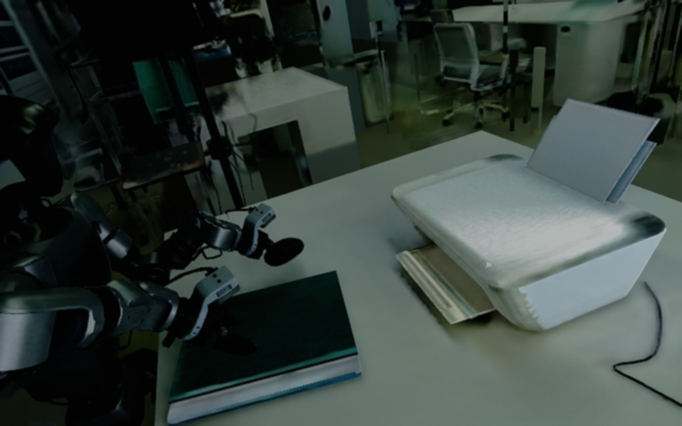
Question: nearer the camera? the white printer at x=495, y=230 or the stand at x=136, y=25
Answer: white printer

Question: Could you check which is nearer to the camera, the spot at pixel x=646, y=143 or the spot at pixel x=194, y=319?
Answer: spot at pixel x=194, y=319

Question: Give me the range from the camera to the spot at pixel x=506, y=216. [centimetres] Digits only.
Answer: 77.3

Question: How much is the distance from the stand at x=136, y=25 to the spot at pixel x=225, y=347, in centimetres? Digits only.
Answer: 114.0

